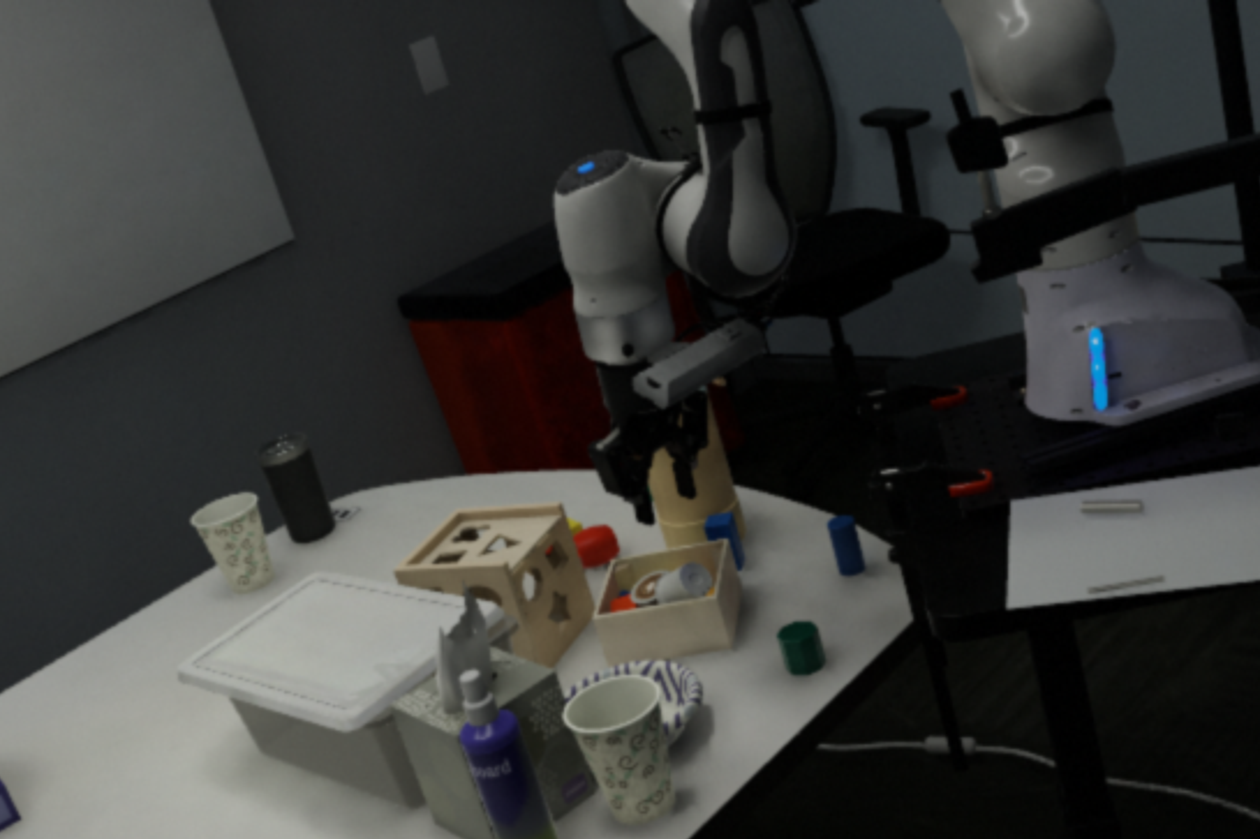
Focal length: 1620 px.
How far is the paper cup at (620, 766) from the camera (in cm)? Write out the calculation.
Actual size ≈ 12.7 cm
Endpoints: (608, 679), (629, 825)
Size in pixels = √((629 - 608)² + (825 - 679)²) = 148 px
Depth = focal length · actual size / size in pixels = 1620 · 12.7 / 148 = 139.0 cm
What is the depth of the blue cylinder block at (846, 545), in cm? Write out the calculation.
Actual size ≈ 6.5 cm
Endpoints: (839, 515), (853, 575)
Size in pixels = √((853 - 839)² + (575 - 515)²) = 62 px
Depth = focal length · actual size / size in pixels = 1620 · 6.5 / 62 = 169.8 cm
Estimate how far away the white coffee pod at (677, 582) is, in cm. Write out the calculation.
Actual size ≈ 6.2 cm
Endpoints: (654, 587), (712, 576)
Size in pixels = √((712 - 654)² + (587 - 576)²) = 59 px
Depth = focal length · actual size / size in pixels = 1620 · 6.2 / 59 = 170.2 cm
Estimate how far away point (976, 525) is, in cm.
143.0
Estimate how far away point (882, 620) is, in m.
1.608
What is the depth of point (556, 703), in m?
1.431
